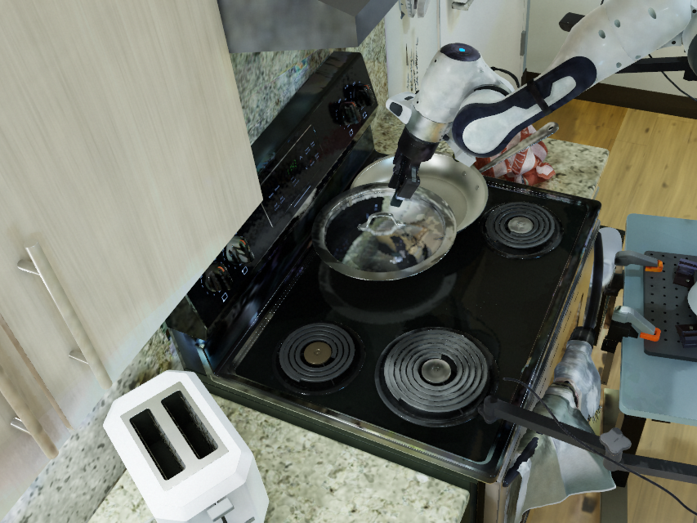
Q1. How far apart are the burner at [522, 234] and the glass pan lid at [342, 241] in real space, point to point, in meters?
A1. Somewhere around 0.40 m.

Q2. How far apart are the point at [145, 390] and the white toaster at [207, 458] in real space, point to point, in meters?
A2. Somewhere around 0.19 m.

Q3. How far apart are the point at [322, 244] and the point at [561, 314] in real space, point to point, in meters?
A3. Somewhere around 0.52 m.

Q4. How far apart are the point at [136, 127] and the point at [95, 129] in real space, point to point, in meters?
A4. Somewhere around 0.06 m.

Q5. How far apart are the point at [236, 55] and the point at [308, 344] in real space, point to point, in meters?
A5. Somewhere around 0.59 m.

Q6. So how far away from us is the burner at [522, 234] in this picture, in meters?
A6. Close to 1.71 m.

